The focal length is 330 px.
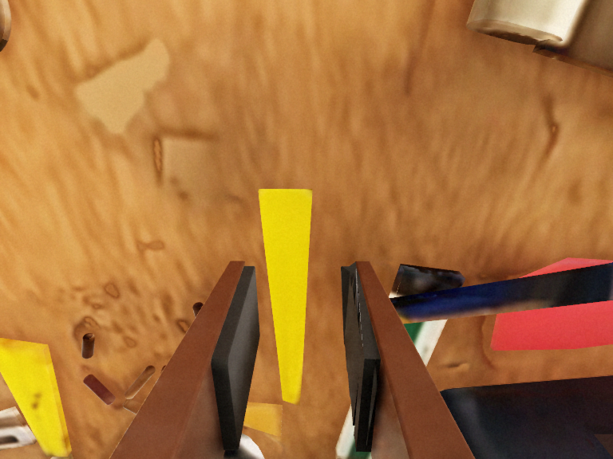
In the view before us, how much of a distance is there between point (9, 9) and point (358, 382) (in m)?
0.113

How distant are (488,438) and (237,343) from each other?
0.083 m

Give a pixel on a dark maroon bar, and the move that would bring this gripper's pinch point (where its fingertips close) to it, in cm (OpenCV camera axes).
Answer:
[98, 387], offset (-7.4, 3.6, 2.3)

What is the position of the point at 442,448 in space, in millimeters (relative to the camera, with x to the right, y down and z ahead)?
(18, 29, 44)

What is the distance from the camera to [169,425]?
0.155 feet

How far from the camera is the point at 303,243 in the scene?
9.8 centimetres

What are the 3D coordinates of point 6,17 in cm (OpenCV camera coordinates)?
(-6.8, -4.8, 7.4)

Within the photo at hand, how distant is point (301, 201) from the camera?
0.093 metres

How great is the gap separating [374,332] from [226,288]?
3.6 cm

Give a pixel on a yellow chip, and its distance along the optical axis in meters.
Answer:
[263,418], 0.128 meters

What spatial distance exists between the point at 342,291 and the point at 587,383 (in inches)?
3.74

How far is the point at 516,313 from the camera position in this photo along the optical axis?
10.9 cm

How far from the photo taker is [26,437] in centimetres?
13.0

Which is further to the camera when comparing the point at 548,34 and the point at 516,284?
the point at 516,284

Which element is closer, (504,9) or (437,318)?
(504,9)

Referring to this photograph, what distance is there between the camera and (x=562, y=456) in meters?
0.091

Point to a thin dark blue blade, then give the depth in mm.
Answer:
(453, 306), 100 mm

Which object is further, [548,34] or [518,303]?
[518,303]

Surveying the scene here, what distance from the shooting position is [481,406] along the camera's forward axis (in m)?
0.108

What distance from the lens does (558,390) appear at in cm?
11.1
